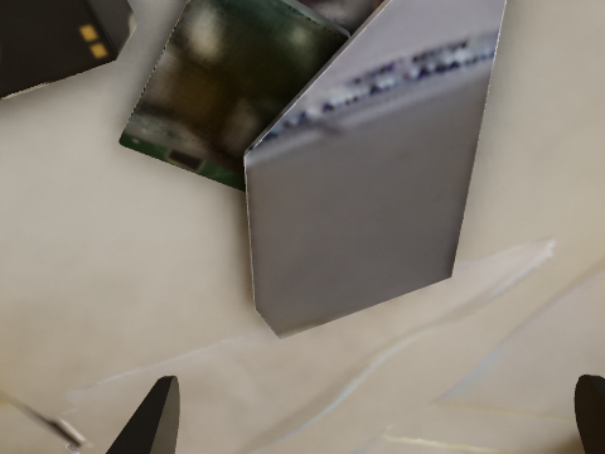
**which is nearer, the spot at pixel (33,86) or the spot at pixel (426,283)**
The spot at pixel (33,86)

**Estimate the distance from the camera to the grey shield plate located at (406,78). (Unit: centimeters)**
10.0 cm

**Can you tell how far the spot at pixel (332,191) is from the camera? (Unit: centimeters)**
11.5 cm

